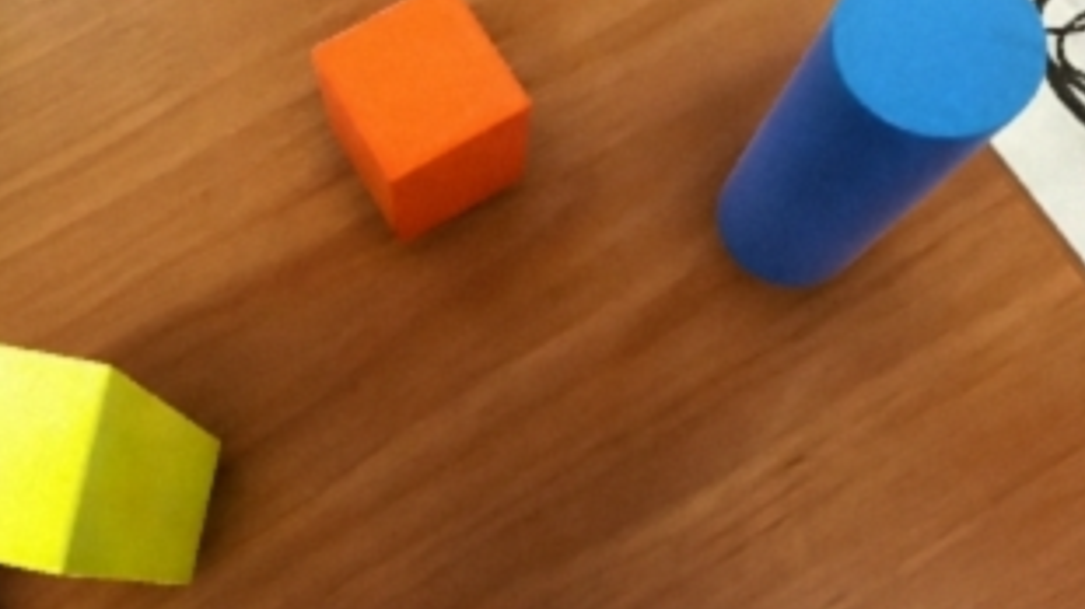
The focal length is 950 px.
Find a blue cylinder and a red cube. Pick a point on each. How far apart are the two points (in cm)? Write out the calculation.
Blue cylinder: pixel (827, 183), depth ≈ 14.9 cm
Red cube: pixel (439, 71), depth ≈ 16.8 cm
Offset across the image ≈ 6.6 cm
Depth offset = 16.8 - 14.9 = 1.9 cm
Distance = √(offset across the image² + depth offset²) = √(6.6² + 1.9²) = 6.9 cm
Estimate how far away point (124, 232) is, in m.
0.20
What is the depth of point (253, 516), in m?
0.18
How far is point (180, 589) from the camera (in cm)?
18.2
